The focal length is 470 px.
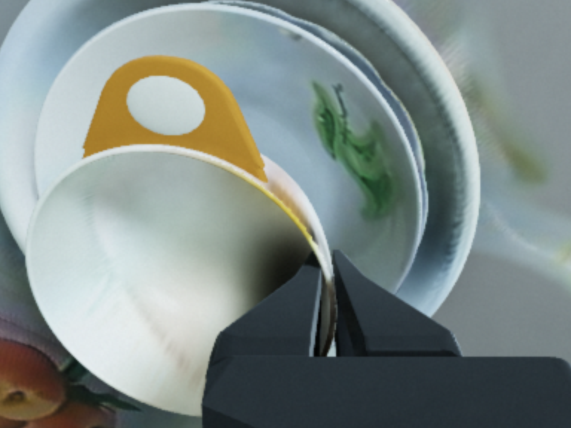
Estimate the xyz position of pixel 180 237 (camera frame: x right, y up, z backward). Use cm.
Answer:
(-4.5, -0.9, -20.8)

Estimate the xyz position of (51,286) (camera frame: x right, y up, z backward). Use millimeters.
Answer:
(-85, -25, -182)

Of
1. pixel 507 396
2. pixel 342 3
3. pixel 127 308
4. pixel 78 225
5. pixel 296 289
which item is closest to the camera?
pixel 507 396

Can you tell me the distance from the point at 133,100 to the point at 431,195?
4.74 inches

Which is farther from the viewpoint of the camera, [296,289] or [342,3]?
[342,3]

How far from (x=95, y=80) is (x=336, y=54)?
98 mm

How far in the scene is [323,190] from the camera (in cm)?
20.5

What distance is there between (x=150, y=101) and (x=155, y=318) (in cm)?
11.1

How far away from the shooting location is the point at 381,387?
0.296 feet

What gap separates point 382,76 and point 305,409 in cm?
12.4

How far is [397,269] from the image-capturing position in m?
0.195

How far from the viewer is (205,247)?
20.8 centimetres

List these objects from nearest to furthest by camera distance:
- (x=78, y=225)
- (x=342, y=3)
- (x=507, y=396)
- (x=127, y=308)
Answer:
1. (x=507, y=396)
2. (x=342, y=3)
3. (x=78, y=225)
4. (x=127, y=308)

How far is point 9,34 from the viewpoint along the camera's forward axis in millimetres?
178

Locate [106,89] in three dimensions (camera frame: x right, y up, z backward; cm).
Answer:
(-5.2, 3.6, -13.3)

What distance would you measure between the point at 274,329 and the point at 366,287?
35 mm

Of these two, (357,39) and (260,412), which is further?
(357,39)

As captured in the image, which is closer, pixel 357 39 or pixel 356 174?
pixel 357 39

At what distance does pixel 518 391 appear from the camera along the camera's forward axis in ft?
0.285

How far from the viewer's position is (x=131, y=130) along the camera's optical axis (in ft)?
0.454

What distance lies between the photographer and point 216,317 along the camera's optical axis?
0.215 metres

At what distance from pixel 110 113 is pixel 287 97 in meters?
0.071

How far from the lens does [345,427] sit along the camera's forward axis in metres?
0.087
